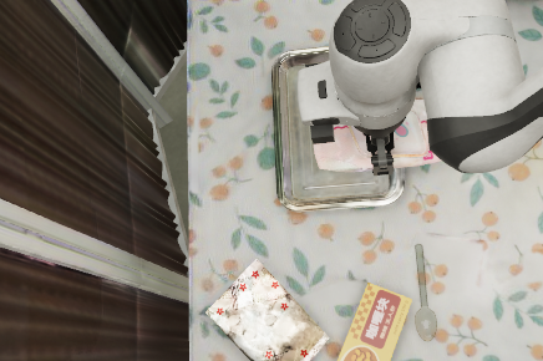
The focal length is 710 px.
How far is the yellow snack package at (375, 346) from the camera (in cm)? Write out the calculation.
Actual span ≈ 6.2 cm
Edge pixels: (347, 336), (392, 353)
Span in pixels = √((392 − 347)² + (353 − 336)²) = 48 px
Depth = focal length × actual span ÷ span in pixels = 710 × 6.2 ÷ 48 = 91.7 cm
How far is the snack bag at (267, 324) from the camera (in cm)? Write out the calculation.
Actual span ≈ 10.1 cm
Edge pixels: (240, 350), (294, 299)
Span in pixels = √((294 − 240)² + (350 − 299)²) = 74 px
Depth = focal length × actual span ÷ span in pixels = 710 × 10.1 ÷ 74 = 96.9 cm
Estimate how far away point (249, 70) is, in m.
1.110
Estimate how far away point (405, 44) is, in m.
0.625
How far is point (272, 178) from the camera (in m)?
1.054
